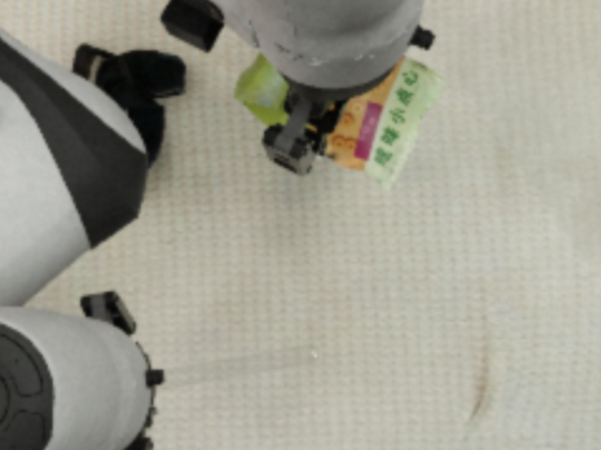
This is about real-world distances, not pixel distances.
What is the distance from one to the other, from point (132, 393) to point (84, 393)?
0.300ft

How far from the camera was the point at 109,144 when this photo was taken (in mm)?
483

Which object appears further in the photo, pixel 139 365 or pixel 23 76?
pixel 139 365

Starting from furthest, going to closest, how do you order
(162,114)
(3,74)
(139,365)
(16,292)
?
(162,114)
(139,365)
(16,292)
(3,74)

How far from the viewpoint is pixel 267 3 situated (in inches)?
15.42

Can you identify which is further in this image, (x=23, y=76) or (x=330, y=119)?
(x=330, y=119)

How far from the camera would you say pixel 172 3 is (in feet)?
1.638

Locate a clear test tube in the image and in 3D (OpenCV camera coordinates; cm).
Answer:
(215,370), at (-7.0, 11.8, 80.0)

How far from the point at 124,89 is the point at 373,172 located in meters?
0.294

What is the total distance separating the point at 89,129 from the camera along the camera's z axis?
1.562 feet

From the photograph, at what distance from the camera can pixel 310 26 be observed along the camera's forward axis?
39.8 cm

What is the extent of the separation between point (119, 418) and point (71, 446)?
79 mm

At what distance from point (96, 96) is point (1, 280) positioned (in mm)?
104

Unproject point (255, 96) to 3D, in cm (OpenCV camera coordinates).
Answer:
(-3.0, -8.4, 64.0)

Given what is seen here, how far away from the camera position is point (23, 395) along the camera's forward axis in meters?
0.431

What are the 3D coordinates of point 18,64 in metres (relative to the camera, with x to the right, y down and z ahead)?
(-0.132, -0.076, 0.454)

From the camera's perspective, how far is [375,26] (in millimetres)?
421

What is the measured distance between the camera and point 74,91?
18.98 inches
